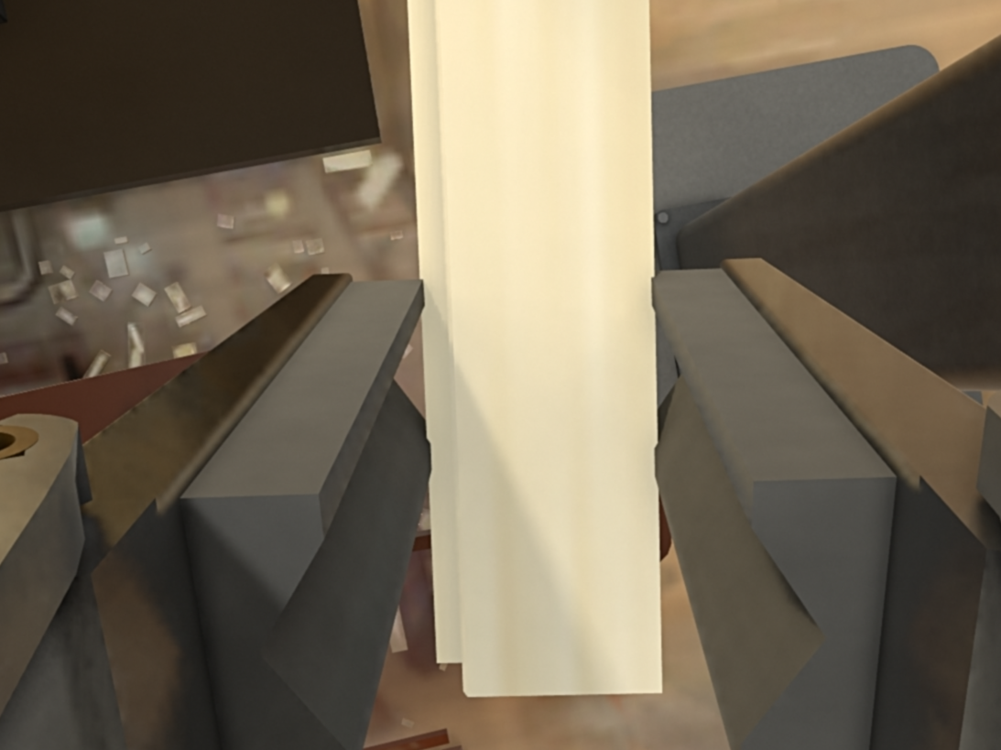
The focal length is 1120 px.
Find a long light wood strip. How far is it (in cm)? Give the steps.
Position in the image: (544, 79)
Opposite edges: (422, 320), (654, 315)
Span in pixels = √((654 - 422)² + (320 - 315)²) = 232 px
True span ≈ 2.4 cm
Depth = focal length · true span / span in pixels = 1120 · 2.4 / 232 = 11.6 cm
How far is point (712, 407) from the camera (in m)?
0.073
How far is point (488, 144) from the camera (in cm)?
11.1
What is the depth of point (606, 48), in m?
0.110
